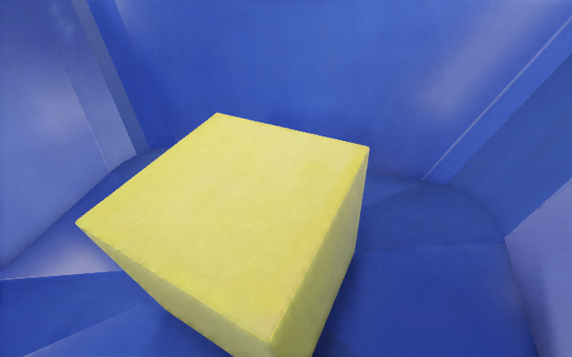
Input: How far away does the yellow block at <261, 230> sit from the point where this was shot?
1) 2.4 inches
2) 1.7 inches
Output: 1
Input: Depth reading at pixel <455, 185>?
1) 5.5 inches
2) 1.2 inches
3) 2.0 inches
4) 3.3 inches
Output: 1
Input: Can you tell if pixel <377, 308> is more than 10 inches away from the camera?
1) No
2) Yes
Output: 1
